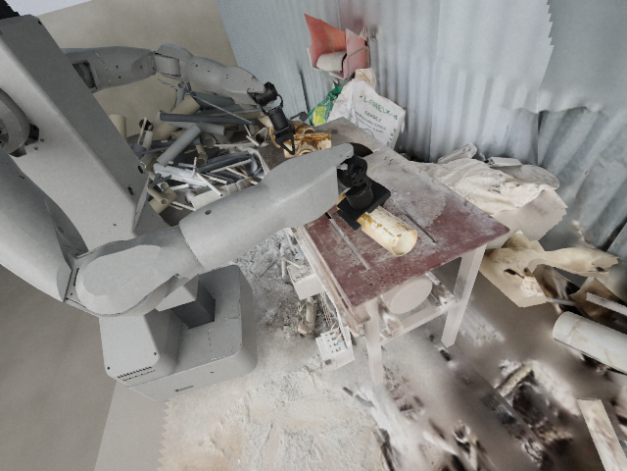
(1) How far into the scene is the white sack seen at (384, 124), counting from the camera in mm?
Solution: Maybe 1538mm.
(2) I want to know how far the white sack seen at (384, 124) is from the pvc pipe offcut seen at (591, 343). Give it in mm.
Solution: Approximately 1236mm.
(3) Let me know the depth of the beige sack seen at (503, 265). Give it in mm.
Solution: About 961mm from the camera.
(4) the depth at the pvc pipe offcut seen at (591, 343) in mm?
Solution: The depth is 813mm.
